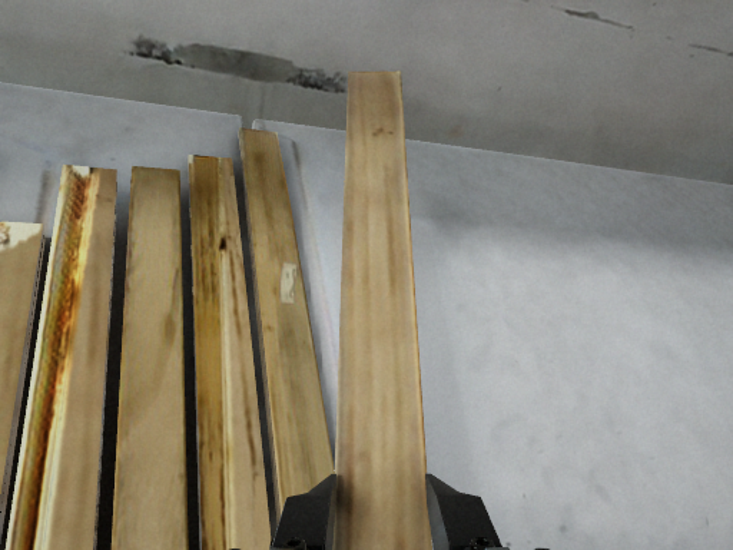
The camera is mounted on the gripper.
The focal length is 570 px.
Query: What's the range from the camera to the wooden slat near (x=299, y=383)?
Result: approx. 33 cm
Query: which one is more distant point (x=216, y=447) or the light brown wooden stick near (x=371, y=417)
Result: point (x=216, y=447)
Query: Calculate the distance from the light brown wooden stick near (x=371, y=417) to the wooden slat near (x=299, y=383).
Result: approx. 13 cm
